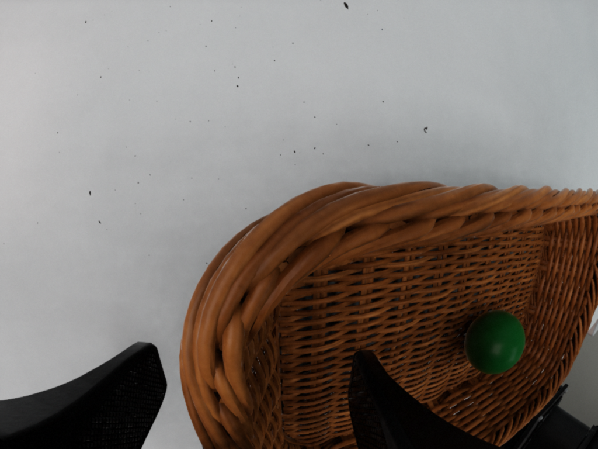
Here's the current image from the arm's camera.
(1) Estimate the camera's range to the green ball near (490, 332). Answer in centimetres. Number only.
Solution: 14.6
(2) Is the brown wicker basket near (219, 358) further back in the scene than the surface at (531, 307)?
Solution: No.
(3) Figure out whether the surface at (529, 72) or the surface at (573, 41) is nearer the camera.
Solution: surface at (529, 72)
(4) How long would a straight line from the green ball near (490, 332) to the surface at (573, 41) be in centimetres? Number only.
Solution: 34.2
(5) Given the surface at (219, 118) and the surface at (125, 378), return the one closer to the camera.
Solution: surface at (125, 378)
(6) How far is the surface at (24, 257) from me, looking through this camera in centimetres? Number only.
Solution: 9.0
